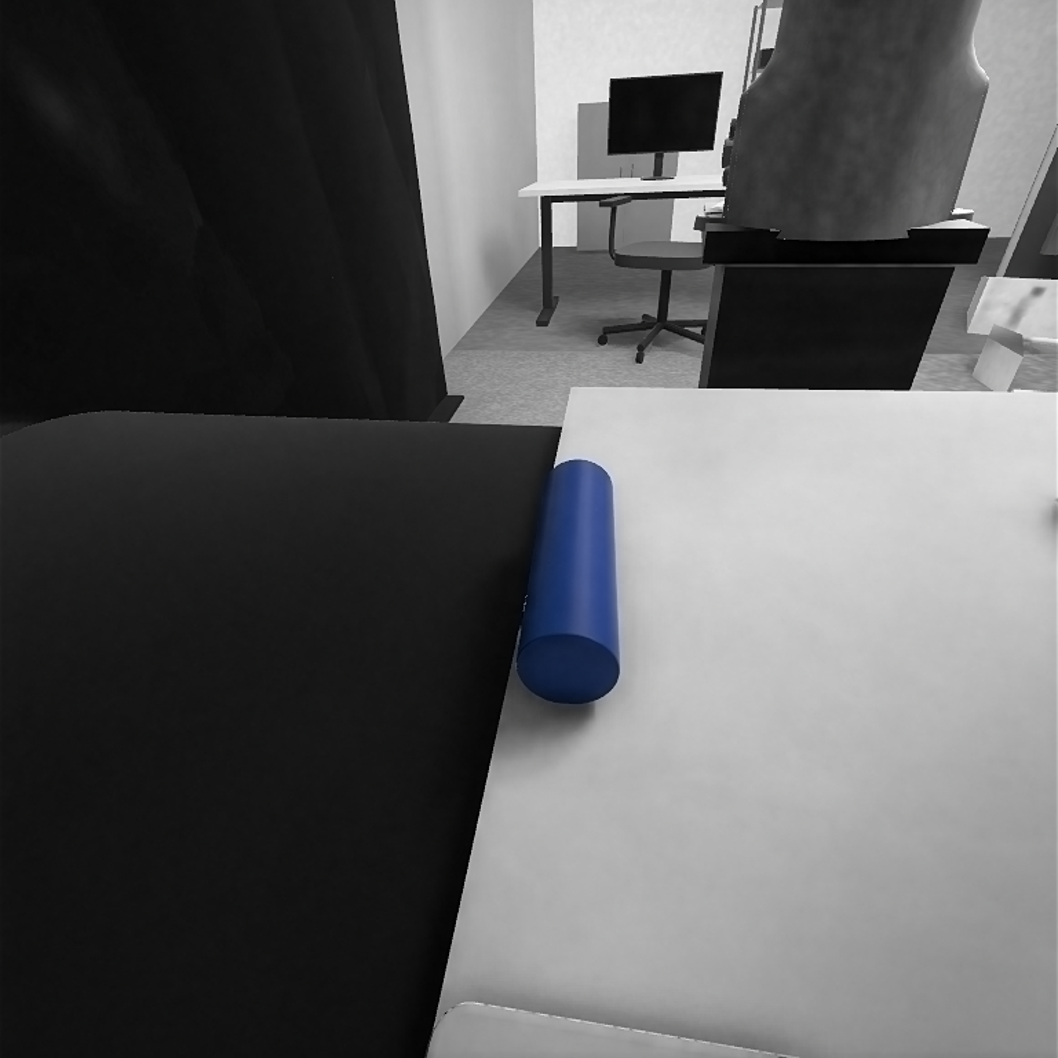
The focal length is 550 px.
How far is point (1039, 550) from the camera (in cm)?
10.6
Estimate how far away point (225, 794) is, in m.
0.079
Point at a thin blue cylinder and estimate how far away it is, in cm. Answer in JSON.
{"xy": [566, 554], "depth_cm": 8.7}
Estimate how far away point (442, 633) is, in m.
0.103
